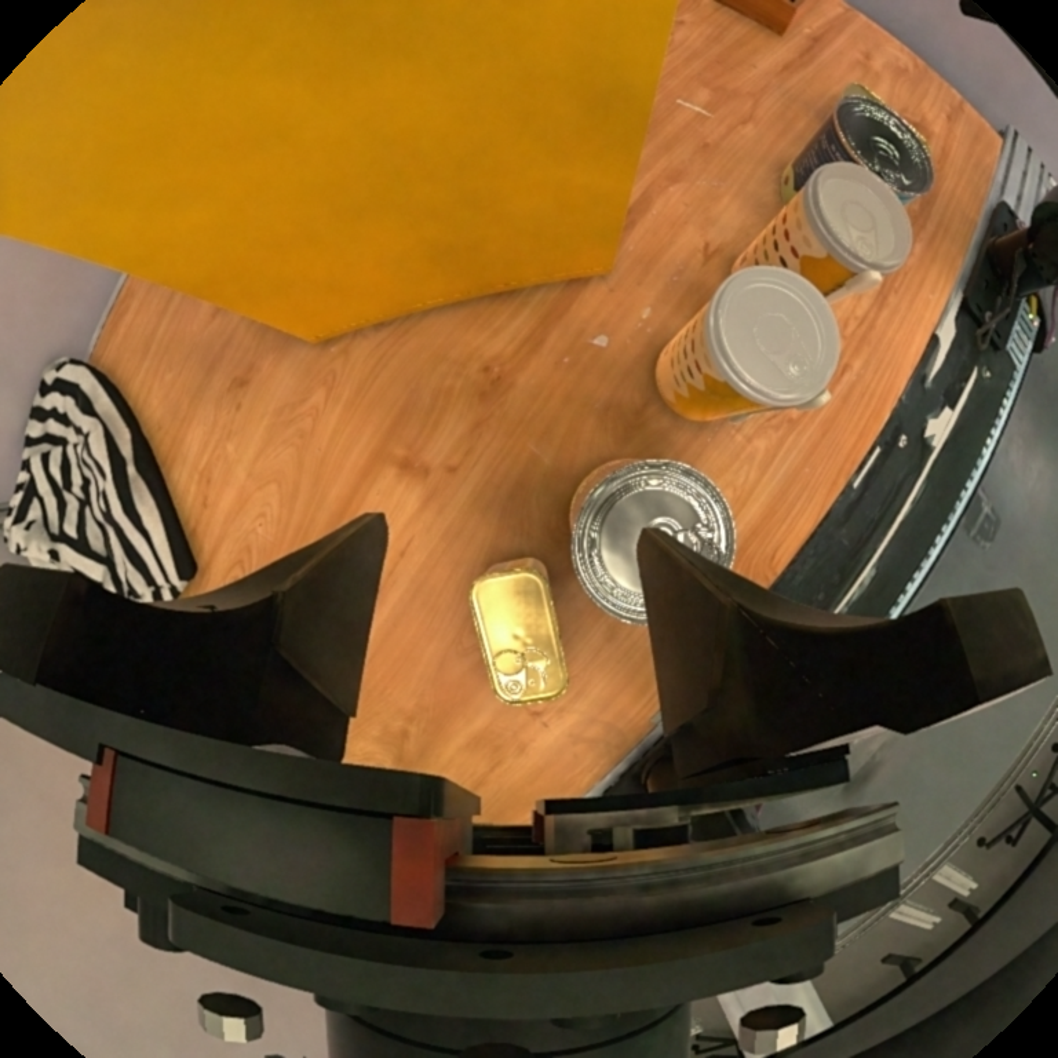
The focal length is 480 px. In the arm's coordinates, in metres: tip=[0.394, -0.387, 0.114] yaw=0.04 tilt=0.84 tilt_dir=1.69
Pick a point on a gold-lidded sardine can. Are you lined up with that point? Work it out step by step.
Gold-lidded sardine can: at (514, 626)
Where the gripper would land if lowered straight down: (543, 480)
Offset right in the picture ≈ -0.015 m
Offset up in the picture ≈ -0.093 m
Picture right, in the arm's axes = (cos(yaw), sin(yaw)) = (cos(0.04), sin(0.04)) = (0.999, 0.040)
Picture up, in the arm's axes = (-sin(yaw), cos(yaw)) = (-0.040, 0.999)
Move = offset right · picture right + offset up · picture up = -0.015 · (0.999, 0.040) + (-0.093) · (-0.040, 0.999) = (-0.011, -0.094) m
New position = tip + move = (0.394, -0.387) + (-0.011, -0.094) = (0.383, -0.481) m
Distance to move = √((-0.011)² + (-0.094)²) = 0.095 m
Lined up (within 0.02 m)? 0.095 ≥ 0.02, so no
